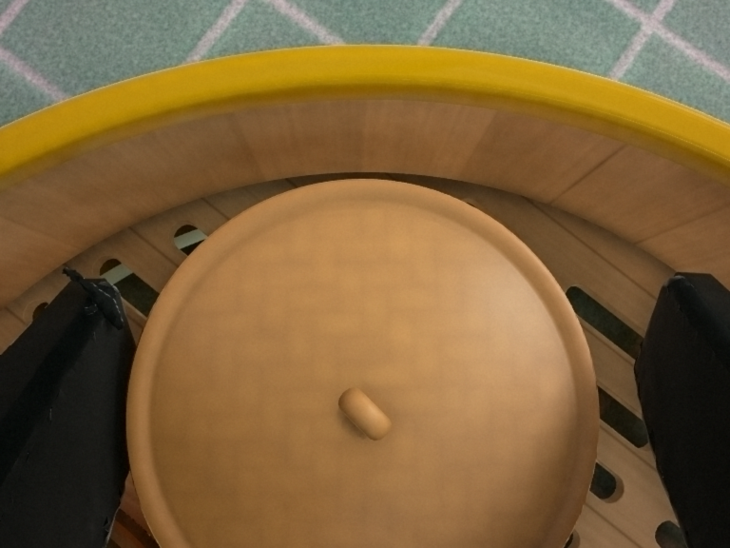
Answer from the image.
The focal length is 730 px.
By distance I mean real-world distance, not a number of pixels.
* **distance between pixel (151, 362) and pixel (536, 542):** 5 cm
* **pixel (361, 283) observed depth:** 9 cm
* **pixel (573, 34) ↔ pixel (531, 508) distance:** 12 cm
* **farther-by pixel (573, 34) vs pixel (669, 360):** 7 cm
